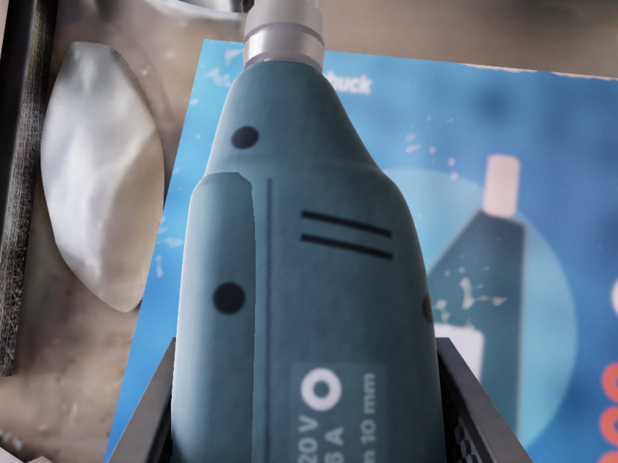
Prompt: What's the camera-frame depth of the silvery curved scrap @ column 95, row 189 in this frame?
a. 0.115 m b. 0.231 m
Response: b

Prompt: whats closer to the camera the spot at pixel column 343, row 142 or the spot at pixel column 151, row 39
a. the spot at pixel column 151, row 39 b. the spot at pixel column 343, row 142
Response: b

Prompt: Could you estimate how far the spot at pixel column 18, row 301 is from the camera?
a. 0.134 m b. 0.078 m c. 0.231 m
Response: c

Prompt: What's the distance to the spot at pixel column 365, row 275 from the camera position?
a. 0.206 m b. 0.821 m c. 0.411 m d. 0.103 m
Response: d

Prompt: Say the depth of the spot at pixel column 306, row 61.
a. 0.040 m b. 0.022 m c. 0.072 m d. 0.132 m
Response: d

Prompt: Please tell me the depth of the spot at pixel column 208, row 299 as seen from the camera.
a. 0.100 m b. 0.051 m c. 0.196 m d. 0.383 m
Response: a

